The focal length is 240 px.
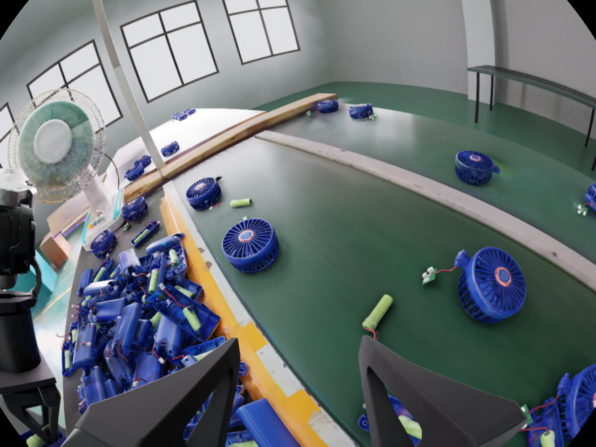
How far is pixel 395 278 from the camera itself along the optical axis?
0.974 ft

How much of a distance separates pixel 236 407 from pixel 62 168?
0.76 m

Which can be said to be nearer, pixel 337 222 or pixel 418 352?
pixel 418 352

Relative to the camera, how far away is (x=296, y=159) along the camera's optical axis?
2.082 feet

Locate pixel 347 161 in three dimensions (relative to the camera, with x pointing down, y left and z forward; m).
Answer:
(-0.144, -0.114, 0.539)

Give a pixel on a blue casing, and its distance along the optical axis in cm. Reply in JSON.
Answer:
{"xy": [85, 336], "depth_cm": 25.0}

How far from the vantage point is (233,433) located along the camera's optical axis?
0.612ft

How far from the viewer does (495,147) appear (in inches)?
18.98

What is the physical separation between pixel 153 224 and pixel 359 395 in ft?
1.96

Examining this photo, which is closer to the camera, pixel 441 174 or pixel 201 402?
pixel 201 402

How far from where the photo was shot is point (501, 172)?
1.321 feet

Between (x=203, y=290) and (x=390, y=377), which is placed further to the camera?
(x=203, y=290)

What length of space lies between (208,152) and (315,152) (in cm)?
42.3

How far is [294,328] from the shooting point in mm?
278

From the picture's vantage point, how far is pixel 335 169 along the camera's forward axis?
1.784ft

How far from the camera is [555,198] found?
0.30 meters

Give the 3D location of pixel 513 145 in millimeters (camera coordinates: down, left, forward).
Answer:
(-224, -623, 472)

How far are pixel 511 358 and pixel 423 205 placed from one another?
290 mm
